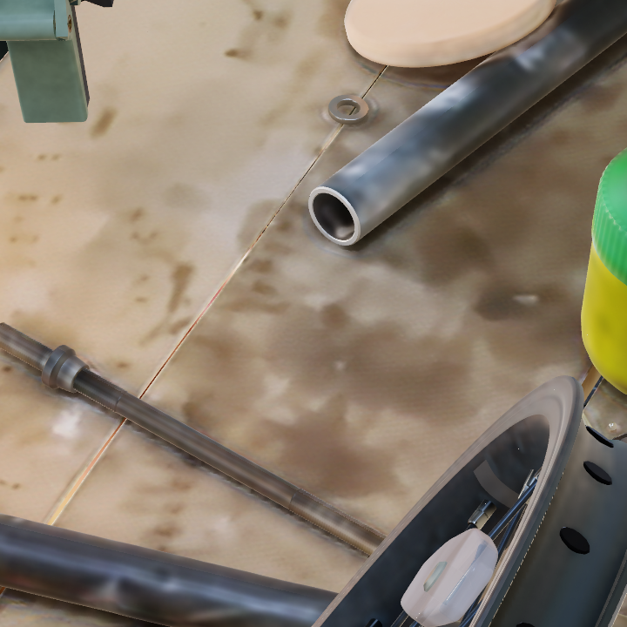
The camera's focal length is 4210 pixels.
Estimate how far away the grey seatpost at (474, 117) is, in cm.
168.4
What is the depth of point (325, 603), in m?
1.495
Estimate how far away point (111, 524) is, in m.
1.558
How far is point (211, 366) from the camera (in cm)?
162.1
